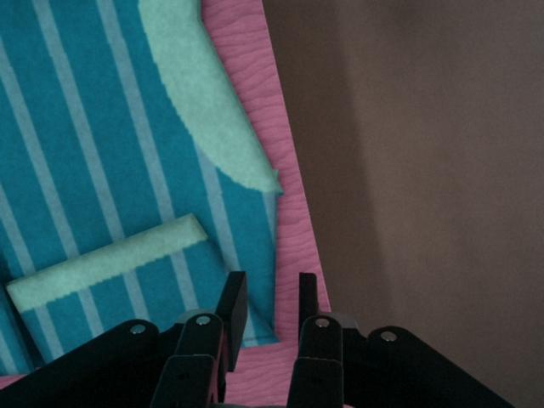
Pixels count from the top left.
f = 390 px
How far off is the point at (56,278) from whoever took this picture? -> 0.198 meters.
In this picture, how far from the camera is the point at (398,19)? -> 0.254 meters.
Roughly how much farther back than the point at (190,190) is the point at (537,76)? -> 0.072 meters.
